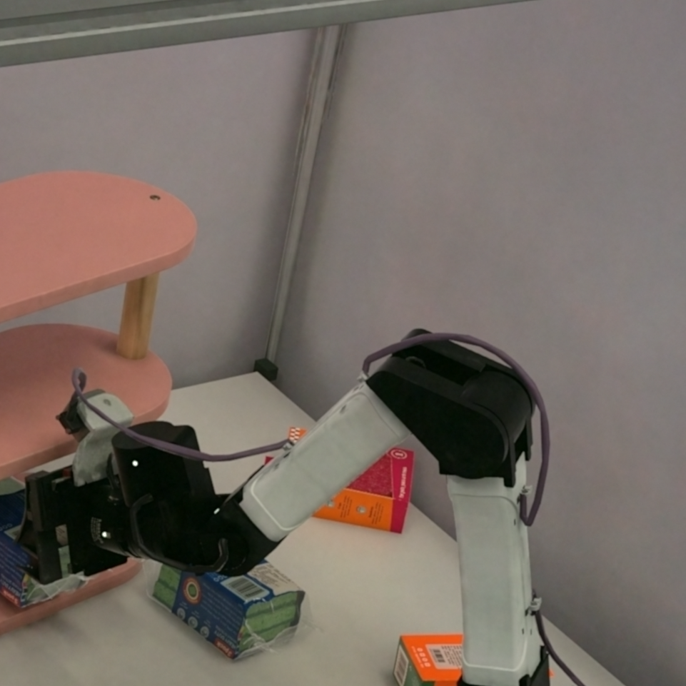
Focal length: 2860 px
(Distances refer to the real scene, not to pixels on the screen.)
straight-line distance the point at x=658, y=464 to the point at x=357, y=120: 54 cm
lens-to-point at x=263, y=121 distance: 299 cm
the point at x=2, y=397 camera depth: 261 cm
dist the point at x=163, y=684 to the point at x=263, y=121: 68 cm
